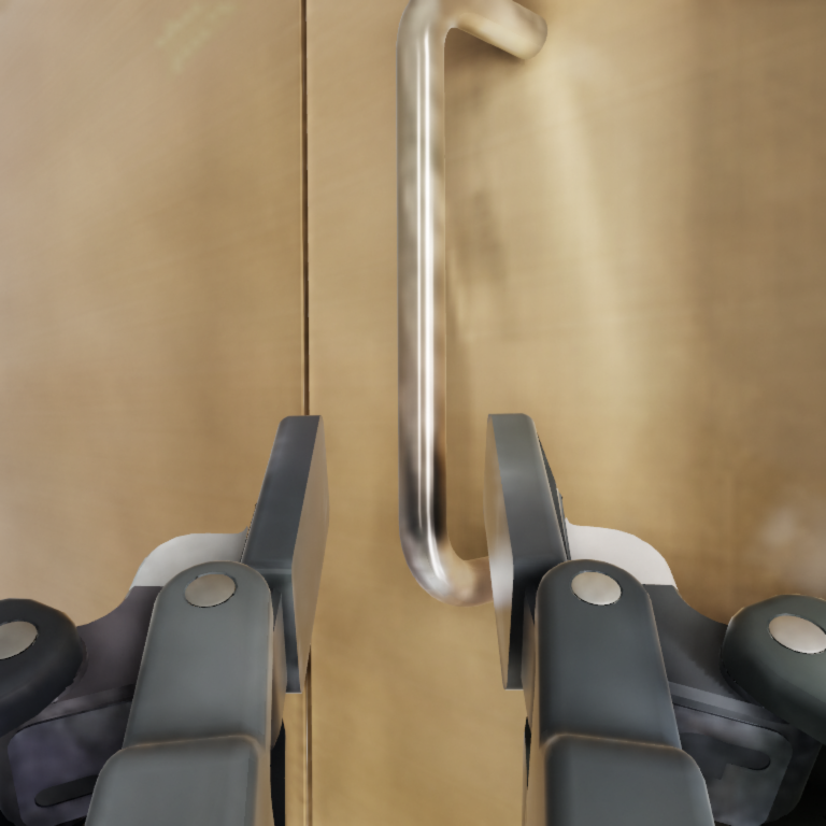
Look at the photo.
### I need the offset from my fingertips to the point at (333, 667) along my own left/right, up/down and forward/back axes. Answer in inches.
0.8 inches to the left; 3.2 inches down; 1.3 inches forward

### What planar nudge makes the fingers point straight at the point at (689, 279), in inches?
1.8 inches to the right; 1.1 inches up

### how far ahead along the gripper direction is the point at (718, 1)
Answer in inches.
1.2 inches

